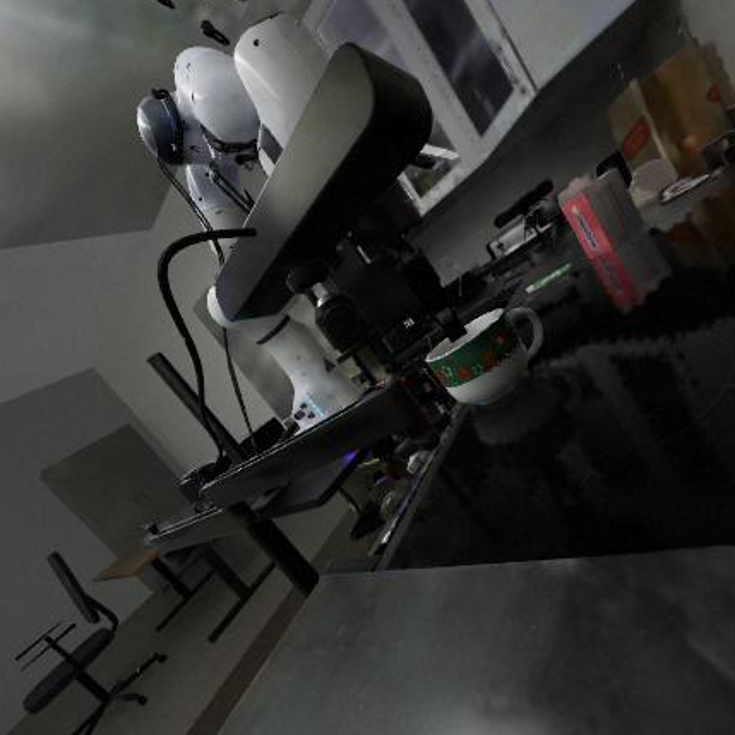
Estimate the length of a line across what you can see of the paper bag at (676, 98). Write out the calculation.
Real size ~ 31.6 cm
Opposite edges: (610, 127), (716, 82)
Size in pixels = sqrt((716 - 610)**2 + (127 - 82)**2) = 115 px
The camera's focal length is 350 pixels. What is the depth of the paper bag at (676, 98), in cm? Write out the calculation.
Depth = focal length * real size / size in pixels = 350 * 31.6 / 115 = 96.2 cm
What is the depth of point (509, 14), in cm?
100.8
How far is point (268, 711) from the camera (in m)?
0.231
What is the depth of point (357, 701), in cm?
19.7
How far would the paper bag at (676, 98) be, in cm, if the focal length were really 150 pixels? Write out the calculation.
Depth = focal length * real size / size in pixels = 150 * 31.6 / 115 = 41.2 cm
